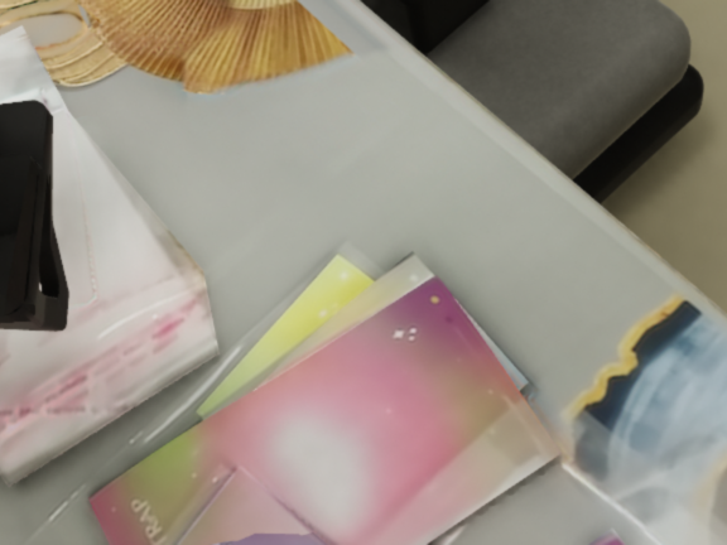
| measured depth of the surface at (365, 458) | 44 centimeters |
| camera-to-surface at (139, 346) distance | 47 centimeters |
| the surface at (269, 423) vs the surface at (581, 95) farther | the surface at (581, 95) |
